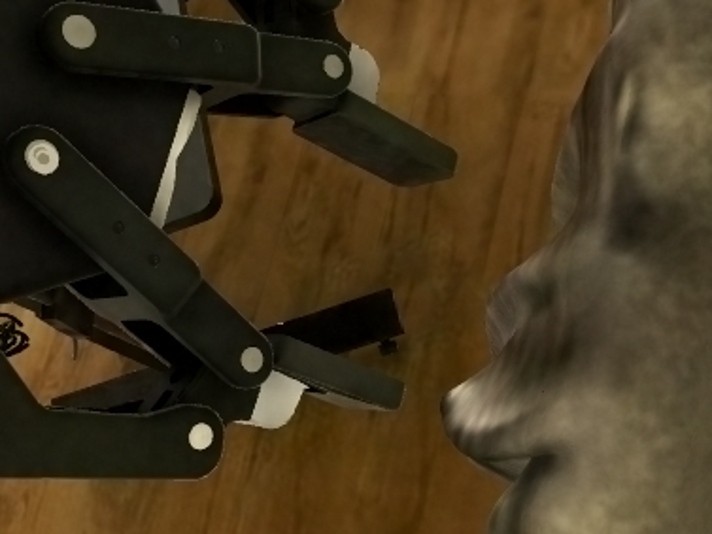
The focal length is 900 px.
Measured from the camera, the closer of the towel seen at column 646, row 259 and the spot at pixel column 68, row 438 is the spot at pixel column 68, row 438.
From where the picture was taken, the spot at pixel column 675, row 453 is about 7.5 in away.
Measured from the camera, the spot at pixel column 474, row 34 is 61.2 in away.
